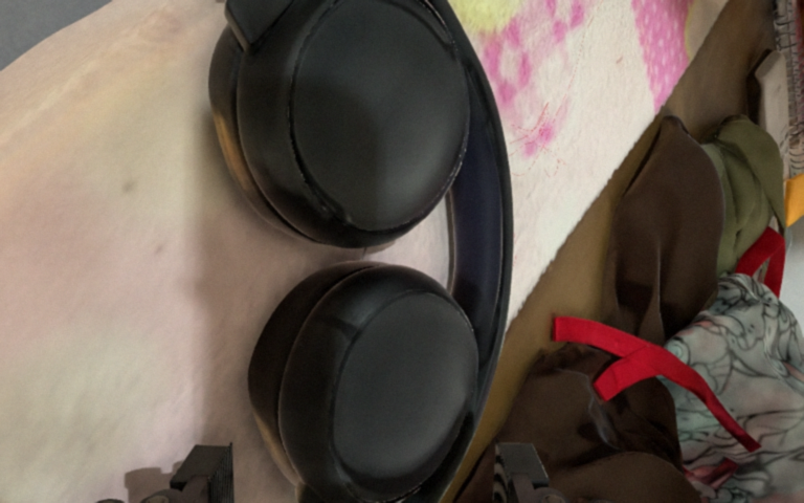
Compute the lateral displacement of pixel column 799, row 484 from the center of the fingertips.
To be in line with pixel column 799, row 484, the fingertips should slide 21.7 centimetres to the right.
Is the gripper going to be short of the black headphones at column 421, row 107 even after moving 1 centimetre in the direction it points? Write 1 for yes and 0 for no.
1
From the fingertips, how far forward (along the gripper axis) is pixel column 799, row 484?
The axial distance from the jaws to pixel column 799, row 484 is 15.6 centimetres.
Before grasping the black headphones, should you move the gripper right? Write 1 for yes and 0 for no.
1
Is pixel column 309, row 244 less than 3 centimetres from where the fingers end? Write 1 for yes and 0 for no.
0
Can you tell how far pixel column 667, row 58 is from the camera?
Relative to the camera, pixel column 667, row 58 sits at a depth of 34.0 centimetres.
Left or right of the claw is pixel column 667, row 58?
Compared with the jaws, pixel column 667, row 58 is off to the right.
